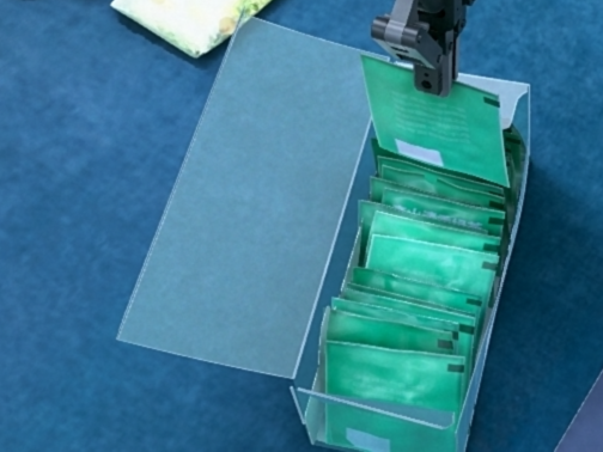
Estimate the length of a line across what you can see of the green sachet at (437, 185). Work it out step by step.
Actual size ≈ 8.4 cm
Edge pixels: (381, 170), (503, 204)
Size in the image = sqrt((503 - 381)^2 + (204 - 170)^2) = 127 px
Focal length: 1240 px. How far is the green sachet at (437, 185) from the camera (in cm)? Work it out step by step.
Depth = focal length * actual size / size in the image = 1240 * 8.4 / 127 = 82.0 cm
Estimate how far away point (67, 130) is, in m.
0.917
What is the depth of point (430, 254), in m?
0.791
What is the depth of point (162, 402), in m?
0.797
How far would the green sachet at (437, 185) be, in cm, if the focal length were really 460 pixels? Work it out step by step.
Depth = focal length * actual size / size in the image = 460 * 8.4 / 127 = 30.4 cm
